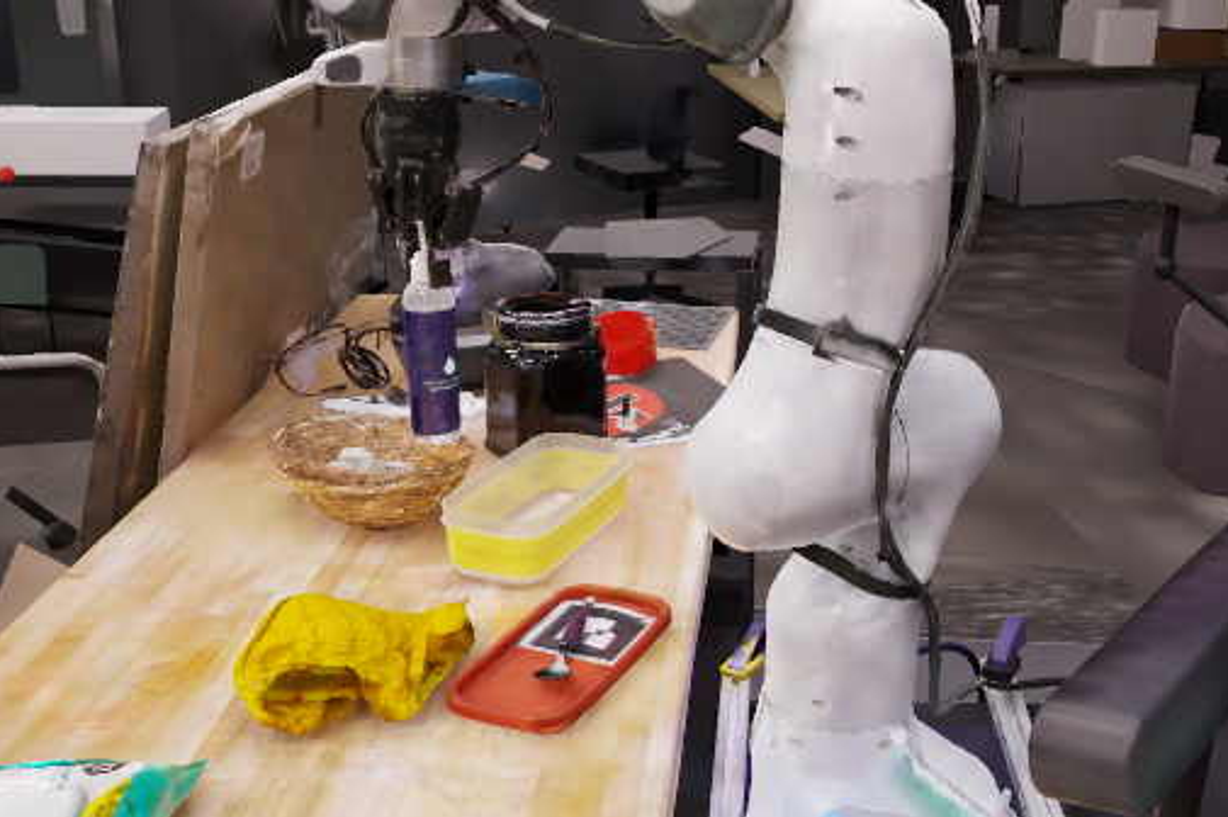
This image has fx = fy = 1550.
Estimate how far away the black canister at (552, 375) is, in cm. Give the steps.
True span ≈ 14.0 cm
Edges: (483, 375), (607, 375)
Span in pixels = 607 − 483 = 124 px
Distance = focal length × true span / span in pixels = 1550 × 14.0 / 124 = 175.0 cm
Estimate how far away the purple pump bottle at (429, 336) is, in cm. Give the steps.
True span ≈ 19.9 cm
Edges: (424, 233), (436, 444)
Span in pixels = √((436 − 424)² + (444 − 233)²) = 211 px
Distance = focal length × true span / span in pixels = 1550 × 19.9 / 211 = 146.2 cm
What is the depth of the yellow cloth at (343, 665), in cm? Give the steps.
True span ≈ 18.1 cm
Edges: (233, 665), (454, 665)
Span in pixels = 454 − 233 = 221 px
Distance = focal length × true span / span in pixels = 1550 × 18.1 / 221 = 126.9 cm
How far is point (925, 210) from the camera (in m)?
0.964
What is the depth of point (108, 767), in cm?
107.0
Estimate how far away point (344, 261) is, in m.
2.347
